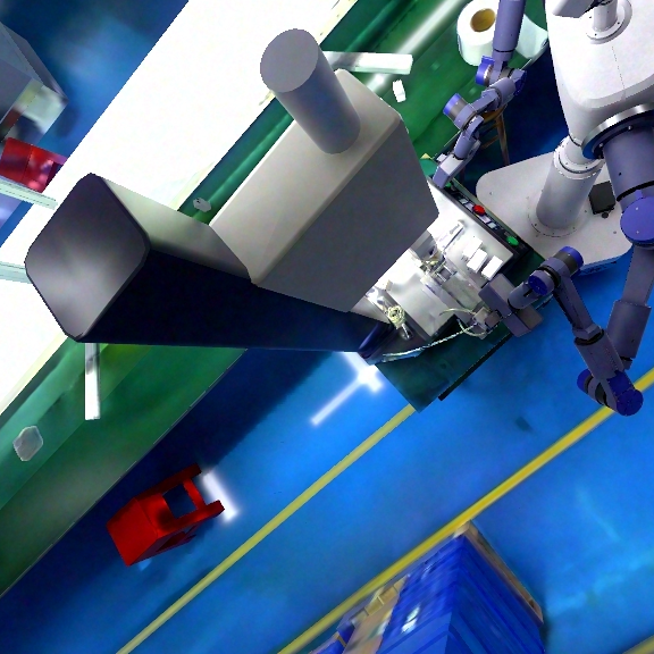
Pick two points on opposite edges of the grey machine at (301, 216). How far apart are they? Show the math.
Actual size ≈ 43.2 cm
Endpoints: (170, 346), (402, 119)
Size in pixels = √((402 - 170)² + (346 - 119)²) = 325 px
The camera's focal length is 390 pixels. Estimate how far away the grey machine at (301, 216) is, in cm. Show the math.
Depth = focal length × actual size / size in pixels = 390 × 43.2 / 325 = 51.8 cm
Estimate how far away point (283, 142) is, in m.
0.56
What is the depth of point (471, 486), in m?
2.08
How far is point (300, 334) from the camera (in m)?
0.80
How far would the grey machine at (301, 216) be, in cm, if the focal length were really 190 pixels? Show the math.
Depth = focal length × actual size / size in pixels = 190 × 43.2 / 325 = 25.3 cm
